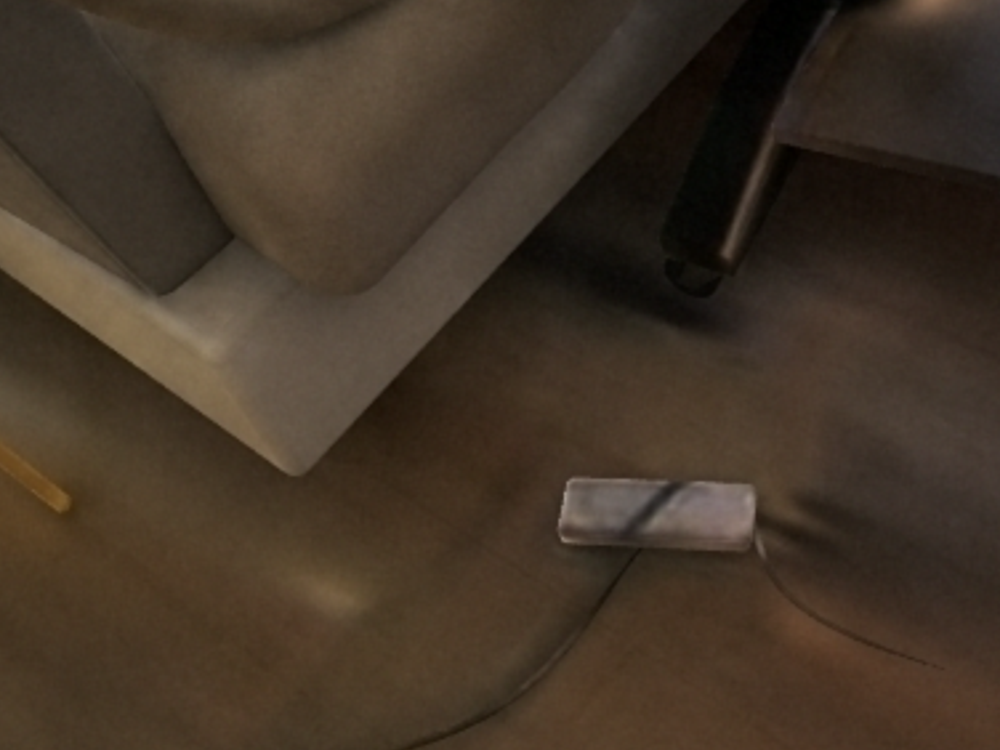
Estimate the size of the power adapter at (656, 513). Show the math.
Actual span ≈ 16.0 cm
Opposite edges: (561, 511), (754, 517)
Span in pixels = √((754 - 561)² + (517 - 511)²) = 193 px
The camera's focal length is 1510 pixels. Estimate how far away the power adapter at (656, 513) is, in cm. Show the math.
Depth = focal length × actual span / span in pixels = 1510 × 16.0 / 193 = 125.2 cm
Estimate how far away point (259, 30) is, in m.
1.026
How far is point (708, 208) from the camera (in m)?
1.287
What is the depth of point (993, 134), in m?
1.215
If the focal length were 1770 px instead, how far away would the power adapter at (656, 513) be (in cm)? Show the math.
Depth = focal length × actual span / span in pixels = 1770 × 16.0 / 193 = 146.7 cm
